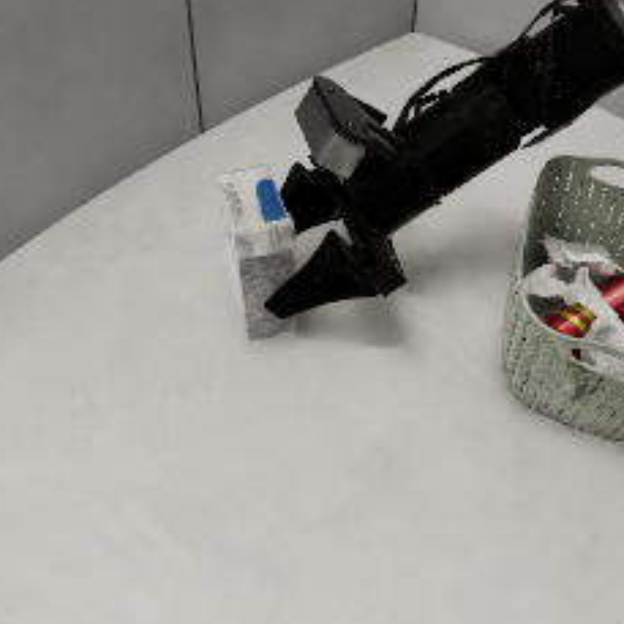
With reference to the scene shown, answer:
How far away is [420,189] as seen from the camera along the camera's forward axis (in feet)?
1.27

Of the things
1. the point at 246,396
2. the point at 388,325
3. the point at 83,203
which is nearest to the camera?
the point at 246,396

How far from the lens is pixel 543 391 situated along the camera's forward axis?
1.242ft

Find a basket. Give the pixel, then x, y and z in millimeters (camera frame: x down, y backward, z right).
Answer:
(592, 407), at (57, -365, 182)

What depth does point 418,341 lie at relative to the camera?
45.1cm

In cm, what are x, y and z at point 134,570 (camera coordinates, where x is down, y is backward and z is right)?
(15.2, -33.2, -10.6)

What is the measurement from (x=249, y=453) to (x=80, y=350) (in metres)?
0.16

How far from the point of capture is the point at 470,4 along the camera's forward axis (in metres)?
0.76

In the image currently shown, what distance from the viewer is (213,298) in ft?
1.57

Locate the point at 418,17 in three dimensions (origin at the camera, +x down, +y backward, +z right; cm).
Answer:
(-43.3, -82.3, 15.5)

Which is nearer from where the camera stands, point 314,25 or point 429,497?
point 429,497

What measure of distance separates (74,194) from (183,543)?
14.04 inches

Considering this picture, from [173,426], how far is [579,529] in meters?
0.28

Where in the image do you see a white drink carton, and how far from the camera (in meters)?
[254, 252], 0.381 meters

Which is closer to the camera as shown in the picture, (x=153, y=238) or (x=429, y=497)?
(x=429, y=497)

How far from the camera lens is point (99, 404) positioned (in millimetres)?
411

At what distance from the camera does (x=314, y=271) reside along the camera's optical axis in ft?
1.29

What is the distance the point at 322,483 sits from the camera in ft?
1.23

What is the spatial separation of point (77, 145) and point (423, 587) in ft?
1.52
